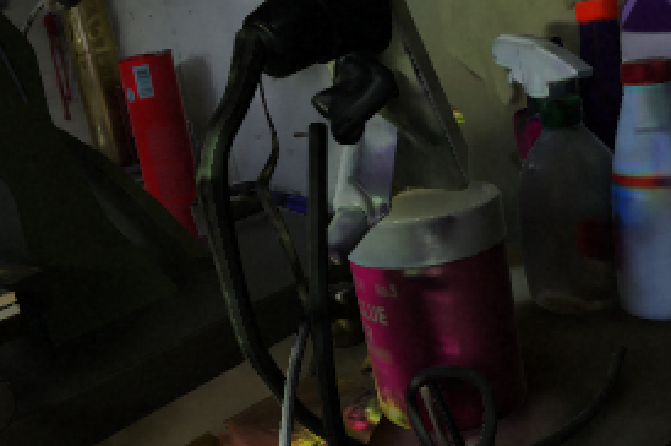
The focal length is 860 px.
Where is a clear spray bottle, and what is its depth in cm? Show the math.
Position in the image: (557, 256)
Edge pixels: (562, 127), (571, 313)
Span in the image = sqrt((571 - 562)^2 + (313 - 127)^2) = 186 px
Actual span ≈ 13.5 cm
Distance = focal length * actual span / span in the image = 860 * 13.5 / 186 = 62.4 cm
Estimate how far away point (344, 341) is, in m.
0.672
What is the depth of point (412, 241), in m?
0.481
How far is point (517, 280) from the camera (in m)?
0.729
